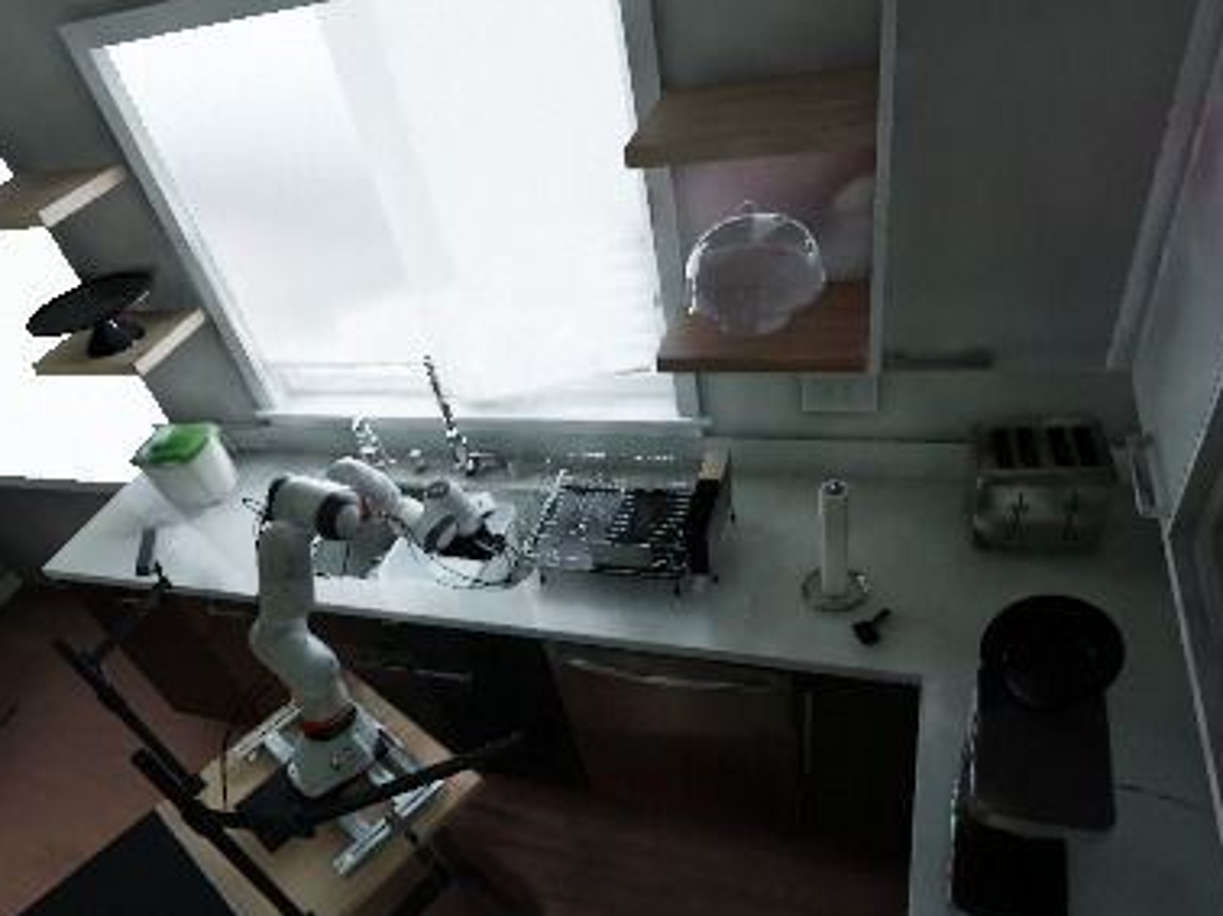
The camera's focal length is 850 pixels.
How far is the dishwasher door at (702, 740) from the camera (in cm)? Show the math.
Physical span ≈ 59.4 cm
Endpoints: (569, 723), (795, 752)
Span in the image = √((795 - 569)² + (752 - 723)²) = 228 px
Distance = focal length · physical span / span in the image = 850 · 59.4 / 228 = 221.4 cm
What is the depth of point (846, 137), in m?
1.365
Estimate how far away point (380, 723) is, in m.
2.154
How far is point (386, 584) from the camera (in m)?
2.261
